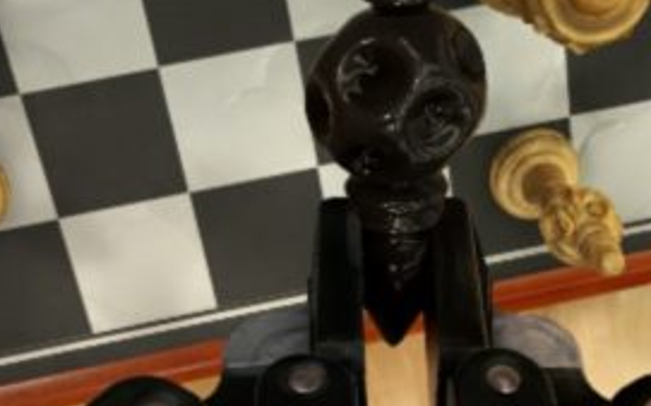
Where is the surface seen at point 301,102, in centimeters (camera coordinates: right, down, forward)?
(-0.7, -3.0, 29.1)

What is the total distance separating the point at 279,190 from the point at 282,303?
0.128 ft

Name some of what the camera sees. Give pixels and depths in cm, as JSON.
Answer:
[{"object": "black bishop", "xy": [380, 123], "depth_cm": 13.5}, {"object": "light wooden chess pawn", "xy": [524, 176], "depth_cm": 29.5}]

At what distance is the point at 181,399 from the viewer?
118 mm

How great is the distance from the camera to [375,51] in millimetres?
137

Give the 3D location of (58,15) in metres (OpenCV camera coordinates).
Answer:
(-0.074, -0.052, 0.273)

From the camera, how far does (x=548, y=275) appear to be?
1.059 feet

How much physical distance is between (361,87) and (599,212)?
0.468 feet

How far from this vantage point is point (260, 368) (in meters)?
0.129

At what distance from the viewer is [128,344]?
316 millimetres

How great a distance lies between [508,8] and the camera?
22.6 cm

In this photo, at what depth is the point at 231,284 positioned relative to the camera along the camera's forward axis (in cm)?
31.2

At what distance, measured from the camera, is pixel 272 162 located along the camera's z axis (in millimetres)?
297

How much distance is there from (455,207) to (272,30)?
0.142m

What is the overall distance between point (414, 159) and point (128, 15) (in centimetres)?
15.9
